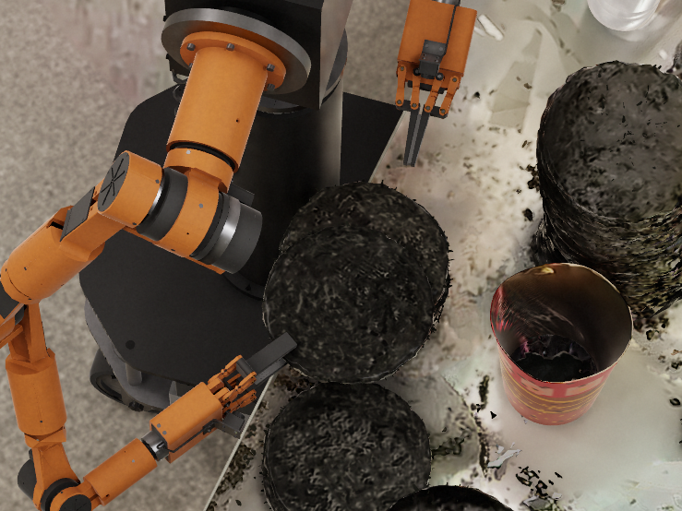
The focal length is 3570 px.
In camera coordinates, the large dark disc @ 377,303 has a depth of 4.38 meters.
Point 541,246 appears at a camera distance of 4.53 meters.
Out of point 190,206 and point 439,59, closest to the camera is point 190,206.
From where the picture was taken, the clear plastic bottle @ 619,0 is about 4.59 meters away.
The range from the camera to point 617,75 is 4.28 meters.
